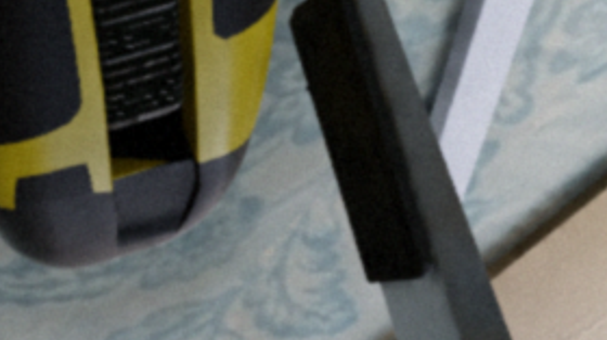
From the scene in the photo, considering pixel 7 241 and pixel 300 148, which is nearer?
pixel 7 241

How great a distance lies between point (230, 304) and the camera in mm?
301

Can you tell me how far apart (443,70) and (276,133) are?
1.29 inches

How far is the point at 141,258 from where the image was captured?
0.275 m

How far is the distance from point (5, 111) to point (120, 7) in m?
0.021

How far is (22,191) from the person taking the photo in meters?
0.205

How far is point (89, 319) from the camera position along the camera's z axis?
0.931ft

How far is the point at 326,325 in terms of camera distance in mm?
325

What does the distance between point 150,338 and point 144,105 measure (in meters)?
0.106

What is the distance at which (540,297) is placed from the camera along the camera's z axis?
34.6 cm

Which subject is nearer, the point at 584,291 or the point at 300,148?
the point at 300,148

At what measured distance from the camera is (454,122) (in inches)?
10.73

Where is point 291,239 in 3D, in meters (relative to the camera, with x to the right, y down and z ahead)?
(-0.002, 0.014, 0.291)

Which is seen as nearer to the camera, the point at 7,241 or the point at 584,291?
the point at 7,241

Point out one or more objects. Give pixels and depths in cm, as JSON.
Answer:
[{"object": "long white strip", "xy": [469, 107], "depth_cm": 27.1}]

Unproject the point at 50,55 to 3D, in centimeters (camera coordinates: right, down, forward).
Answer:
(-3.2, -1.5, 18.5)

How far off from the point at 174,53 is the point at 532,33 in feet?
0.312

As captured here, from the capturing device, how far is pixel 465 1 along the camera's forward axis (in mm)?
256
